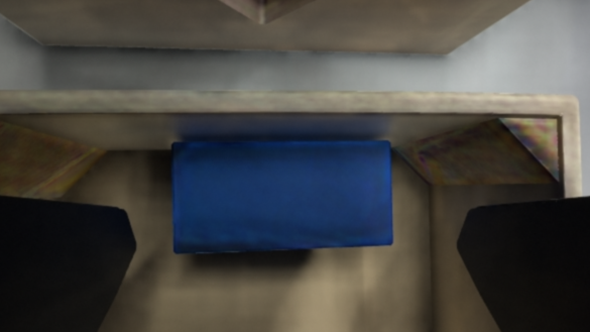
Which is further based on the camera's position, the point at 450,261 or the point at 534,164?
the point at 450,261

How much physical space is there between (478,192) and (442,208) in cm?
2.0

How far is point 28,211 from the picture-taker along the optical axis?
51mm

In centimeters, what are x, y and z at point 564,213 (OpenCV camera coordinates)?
(3.9, 0.7, 5.6)

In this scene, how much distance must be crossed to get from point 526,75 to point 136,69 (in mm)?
142

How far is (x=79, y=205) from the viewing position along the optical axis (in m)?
0.06

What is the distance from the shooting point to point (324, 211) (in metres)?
0.10

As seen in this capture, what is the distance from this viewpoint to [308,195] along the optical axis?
0.328ft

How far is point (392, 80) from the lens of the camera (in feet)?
0.46

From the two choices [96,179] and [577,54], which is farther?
[577,54]

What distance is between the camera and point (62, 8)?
0.10m

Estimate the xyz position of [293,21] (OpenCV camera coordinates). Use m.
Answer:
(0.000, -0.041, 0.110)

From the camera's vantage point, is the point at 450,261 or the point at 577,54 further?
the point at 577,54

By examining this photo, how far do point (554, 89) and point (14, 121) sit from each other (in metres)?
0.17

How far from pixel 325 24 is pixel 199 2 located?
3.6 centimetres

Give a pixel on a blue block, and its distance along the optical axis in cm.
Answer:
[237,208], 9.7 cm

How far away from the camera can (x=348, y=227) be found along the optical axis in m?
0.10

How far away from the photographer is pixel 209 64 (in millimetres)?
131
